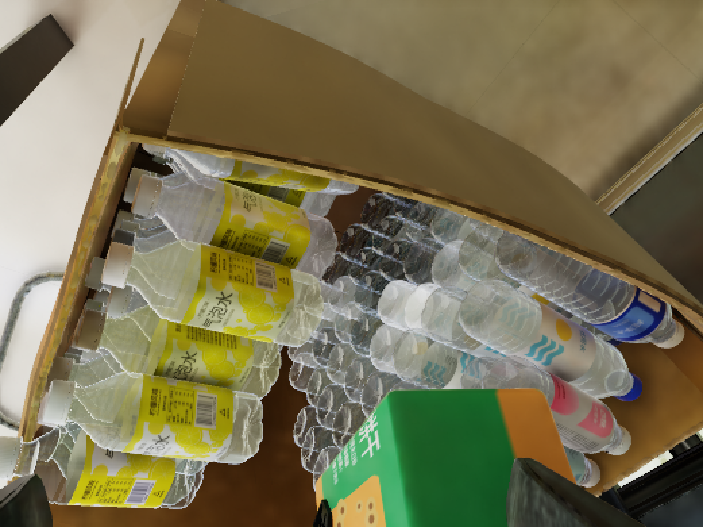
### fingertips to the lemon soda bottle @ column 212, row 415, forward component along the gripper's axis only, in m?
0.263m

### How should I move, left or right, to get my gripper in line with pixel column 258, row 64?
left

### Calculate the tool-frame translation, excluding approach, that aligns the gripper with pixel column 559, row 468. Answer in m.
0.081m right, 0.032m down

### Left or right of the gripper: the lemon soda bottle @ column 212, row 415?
left

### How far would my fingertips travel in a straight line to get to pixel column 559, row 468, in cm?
9.6cm

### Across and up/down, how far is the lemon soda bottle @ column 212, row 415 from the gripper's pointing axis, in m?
0.054m left, 0.184m down

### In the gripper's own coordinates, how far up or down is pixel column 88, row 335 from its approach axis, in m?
0.119m down

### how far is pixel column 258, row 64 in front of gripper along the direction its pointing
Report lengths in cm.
31.7cm

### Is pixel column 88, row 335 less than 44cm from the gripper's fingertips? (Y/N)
Y

